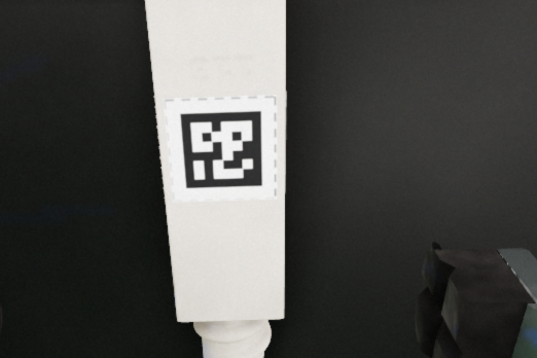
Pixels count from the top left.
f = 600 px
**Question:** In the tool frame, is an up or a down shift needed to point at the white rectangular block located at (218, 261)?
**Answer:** down

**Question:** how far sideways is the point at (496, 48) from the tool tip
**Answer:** right: 7.8 cm

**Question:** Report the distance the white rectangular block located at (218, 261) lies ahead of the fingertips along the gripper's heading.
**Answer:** 5.8 cm

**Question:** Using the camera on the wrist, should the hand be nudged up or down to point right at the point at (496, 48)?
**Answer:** up

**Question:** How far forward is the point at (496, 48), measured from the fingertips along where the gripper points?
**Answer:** 9.2 cm

